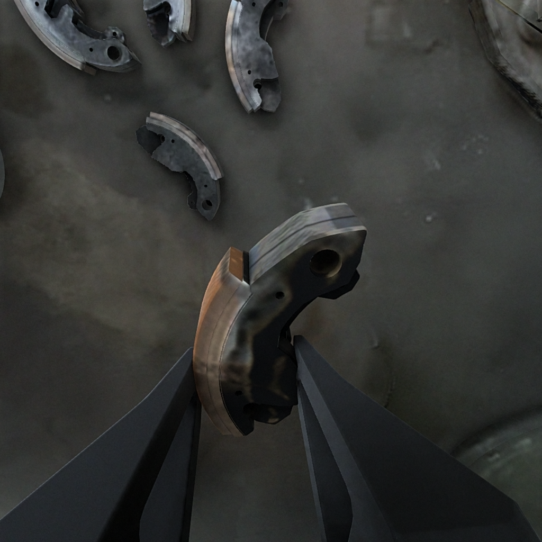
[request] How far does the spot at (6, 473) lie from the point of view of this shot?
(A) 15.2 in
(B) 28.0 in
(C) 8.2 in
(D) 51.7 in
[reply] (A) 15.2 in
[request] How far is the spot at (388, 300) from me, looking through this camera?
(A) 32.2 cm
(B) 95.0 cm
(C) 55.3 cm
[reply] (A) 32.2 cm
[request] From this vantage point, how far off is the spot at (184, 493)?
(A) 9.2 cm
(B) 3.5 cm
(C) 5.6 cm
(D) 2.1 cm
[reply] (A) 9.2 cm
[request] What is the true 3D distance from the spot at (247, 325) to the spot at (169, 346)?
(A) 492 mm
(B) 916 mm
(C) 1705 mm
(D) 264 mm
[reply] (D) 264 mm
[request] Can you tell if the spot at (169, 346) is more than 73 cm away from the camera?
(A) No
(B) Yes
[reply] (A) No
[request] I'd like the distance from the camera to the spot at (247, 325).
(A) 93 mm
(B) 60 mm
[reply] (A) 93 mm
